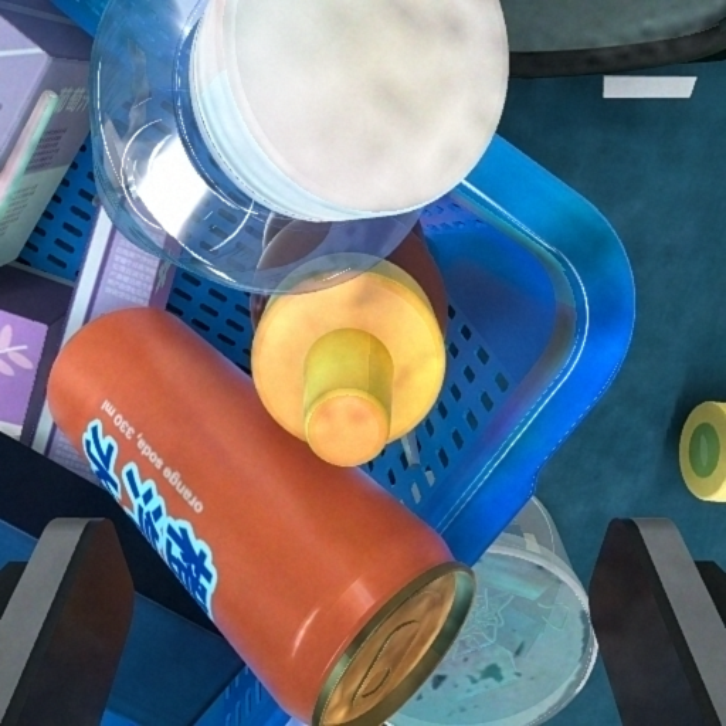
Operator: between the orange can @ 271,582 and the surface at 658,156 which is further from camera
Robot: The surface at 658,156.
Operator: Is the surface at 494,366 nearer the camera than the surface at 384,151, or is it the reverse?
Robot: The surface at 384,151.
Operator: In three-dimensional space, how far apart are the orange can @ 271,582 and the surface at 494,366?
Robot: 9.2 centimetres.
